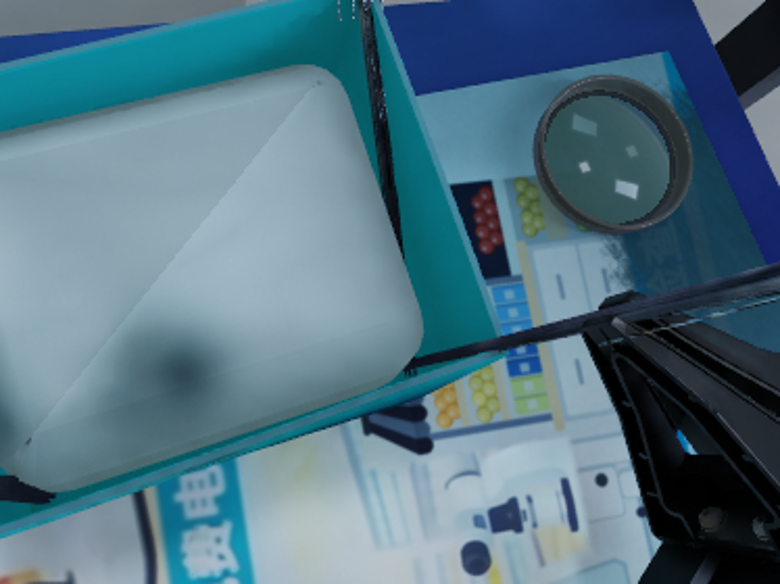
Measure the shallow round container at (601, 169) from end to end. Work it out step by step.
Physical size ≈ 9.0 cm
Edges: (554, 97), (671, 213)
Apparent size = √((671 - 554)² + (213 - 97)²) = 165 px
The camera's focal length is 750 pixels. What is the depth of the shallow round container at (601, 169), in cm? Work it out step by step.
Depth = focal length · physical size / apparent size = 750 · 9.0 / 165 = 40.9 cm
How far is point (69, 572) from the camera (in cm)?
34.5
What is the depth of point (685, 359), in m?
0.19
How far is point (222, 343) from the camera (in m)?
0.28
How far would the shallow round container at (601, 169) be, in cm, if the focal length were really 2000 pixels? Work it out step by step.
Depth = focal length · physical size / apparent size = 2000 · 9.0 / 165 = 109.1 cm
